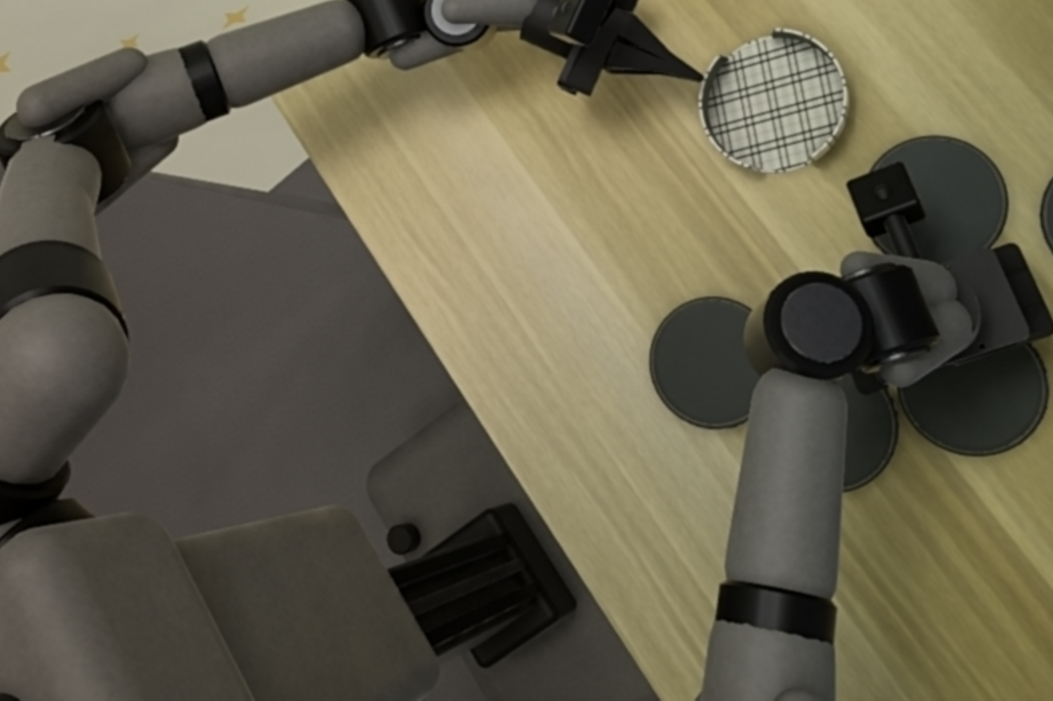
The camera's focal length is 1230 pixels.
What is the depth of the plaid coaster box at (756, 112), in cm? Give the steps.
Real span: about 11.6 cm
Edges: (708, 136), (842, 72)
Apparent span = sqrt((842 - 708)^2 + (136 - 72)^2) = 148 px
Distance = focal length * real span / apparent span = 1230 * 11.6 / 148 = 96.4 cm
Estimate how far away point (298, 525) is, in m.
0.951
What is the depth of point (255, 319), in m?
2.055
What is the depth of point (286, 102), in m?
1.205
